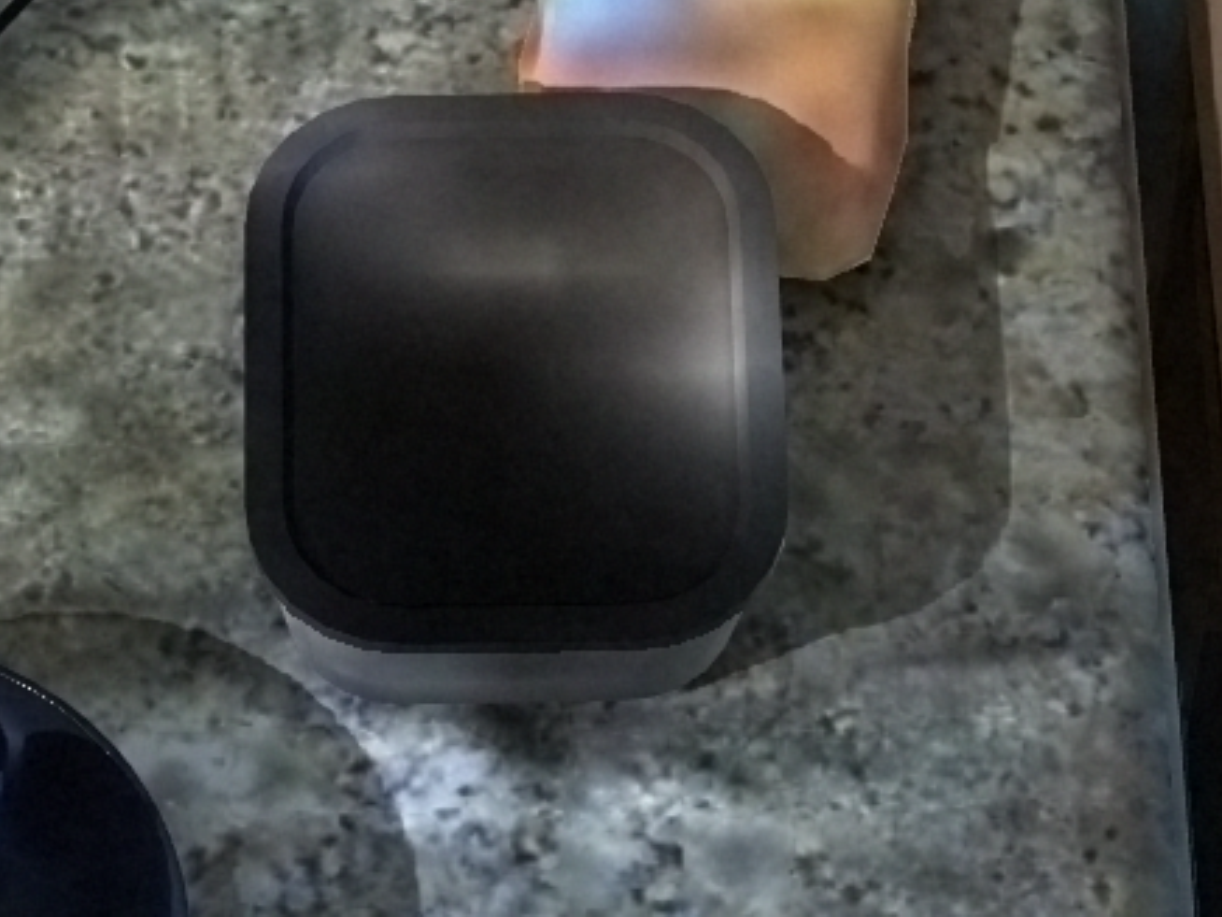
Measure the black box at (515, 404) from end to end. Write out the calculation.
Physical span ≈ 17.1 cm
Edge pixels: (515, 92), (515, 701)
Span in the image = 701 - 92 = 609 px
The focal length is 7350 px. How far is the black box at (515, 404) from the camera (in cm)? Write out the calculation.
Distance from the camera = focal length * physical span / span in the image = 7350 * 17.1 / 609 = 206.4 cm
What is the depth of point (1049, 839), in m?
1.973
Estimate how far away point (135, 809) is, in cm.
191.4
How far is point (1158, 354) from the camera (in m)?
2.678
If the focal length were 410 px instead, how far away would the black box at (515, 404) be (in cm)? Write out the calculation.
Distance from the camera = focal length * physical span / span in the image = 410 * 17.1 / 609 = 11.5 cm
